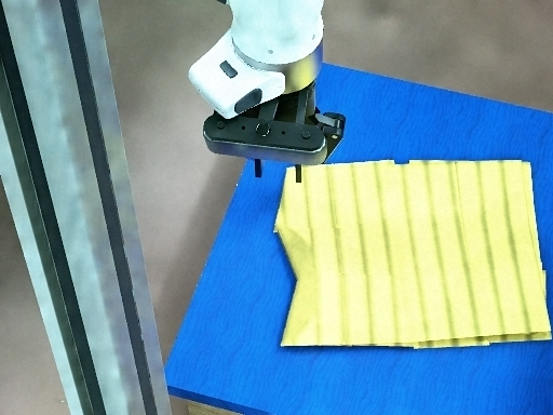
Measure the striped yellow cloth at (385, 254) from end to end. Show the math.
Actual size ≈ 26.7 cm
Endpoints: (288, 259), (538, 247)
Apparent size = √((538 - 288)² + (259 - 247)²) = 250 px
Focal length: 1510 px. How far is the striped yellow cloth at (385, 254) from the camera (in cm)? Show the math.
Distance = focal length × actual size / apparent size = 1510 × 26.7 / 250 = 161.3 cm
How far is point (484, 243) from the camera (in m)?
1.615
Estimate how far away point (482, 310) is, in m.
1.564
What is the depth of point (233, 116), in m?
1.442
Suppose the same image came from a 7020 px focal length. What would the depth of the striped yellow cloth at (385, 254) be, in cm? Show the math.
Distance = focal length × actual size / apparent size = 7020 × 26.7 / 250 = 749.7 cm
